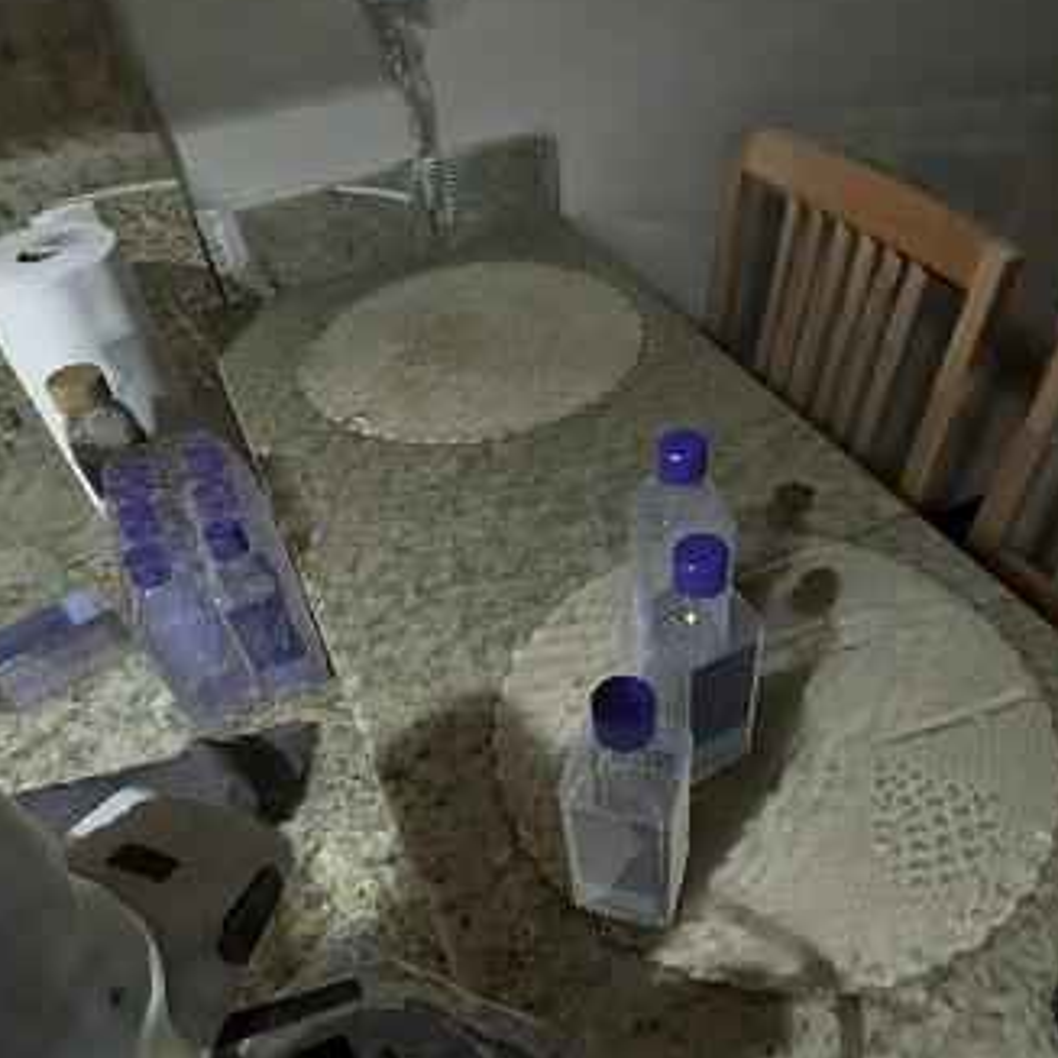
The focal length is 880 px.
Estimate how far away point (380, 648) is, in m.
0.694
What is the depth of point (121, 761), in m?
0.779
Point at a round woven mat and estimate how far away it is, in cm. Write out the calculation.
Position in the image: (454, 331)
Opposite edges: (297, 370), (643, 335)
Span in pixels = √((643 − 297)² + (370 − 335)²) = 348 px
Real span ≈ 38.5 cm
Distance = focal length × real span ÷ span in pixels = 880 × 38.5 ÷ 348 = 97.4 cm
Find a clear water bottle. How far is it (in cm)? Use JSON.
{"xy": [635, 797], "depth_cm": 42.6}
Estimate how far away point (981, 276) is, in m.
0.910
